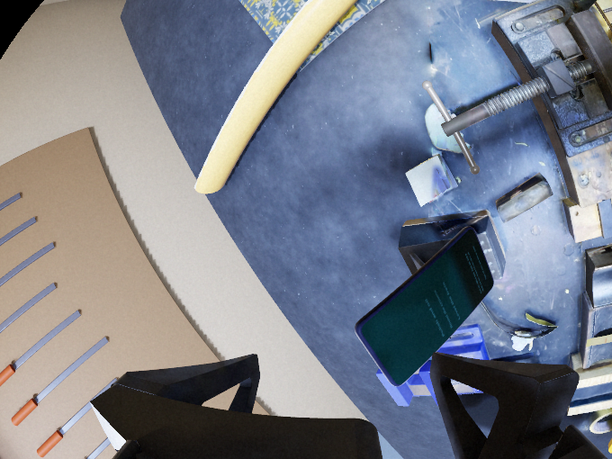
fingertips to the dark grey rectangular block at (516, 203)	right by 17.3cm; up by 9.3cm; forward by 10.7cm
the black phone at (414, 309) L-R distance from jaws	right by 5.9cm
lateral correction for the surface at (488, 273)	right by 15.0cm
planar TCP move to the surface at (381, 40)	right by 4.6cm; up by 27.9cm
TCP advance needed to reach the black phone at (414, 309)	8.3cm
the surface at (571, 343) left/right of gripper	right
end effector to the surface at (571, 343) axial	13.3cm
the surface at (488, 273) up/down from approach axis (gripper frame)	up by 2.2cm
